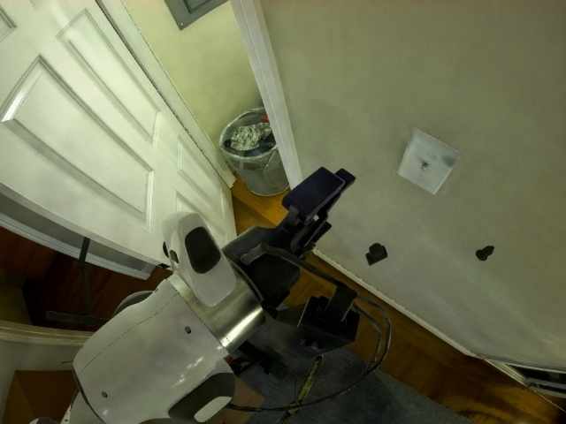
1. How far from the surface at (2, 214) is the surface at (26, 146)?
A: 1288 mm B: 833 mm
B
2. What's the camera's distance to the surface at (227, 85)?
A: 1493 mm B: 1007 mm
A
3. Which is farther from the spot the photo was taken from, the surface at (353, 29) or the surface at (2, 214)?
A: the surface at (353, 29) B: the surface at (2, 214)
B
